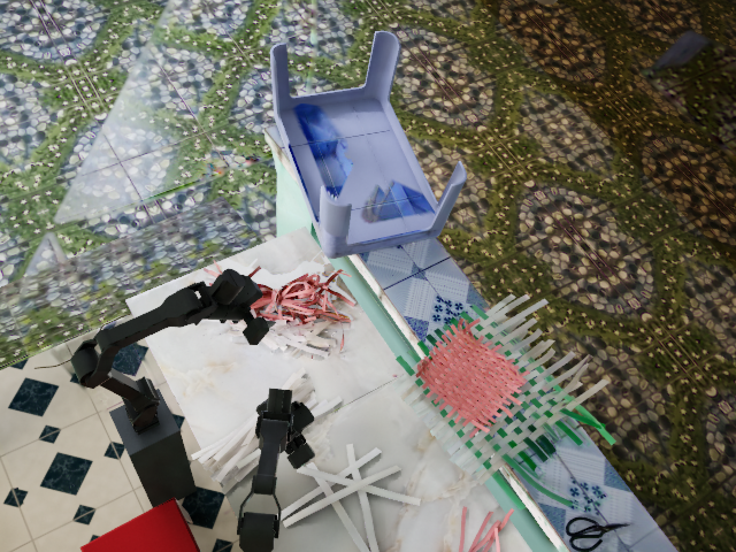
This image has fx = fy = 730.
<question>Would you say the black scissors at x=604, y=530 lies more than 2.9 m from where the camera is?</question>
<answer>No.</answer>
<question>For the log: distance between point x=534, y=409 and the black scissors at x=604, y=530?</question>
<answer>0.34 m.</answer>
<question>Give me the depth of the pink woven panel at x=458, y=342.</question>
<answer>2.01 m.</answer>
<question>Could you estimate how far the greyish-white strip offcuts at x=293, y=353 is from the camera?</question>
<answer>2.09 m.</answer>
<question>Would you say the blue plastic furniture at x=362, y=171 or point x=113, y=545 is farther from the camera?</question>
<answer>The blue plastic furniture at x=362, y=171.</answer>
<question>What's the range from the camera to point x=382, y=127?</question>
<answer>2.43 m.</answer>
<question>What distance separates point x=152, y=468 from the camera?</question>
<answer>2.02 m.</answer>
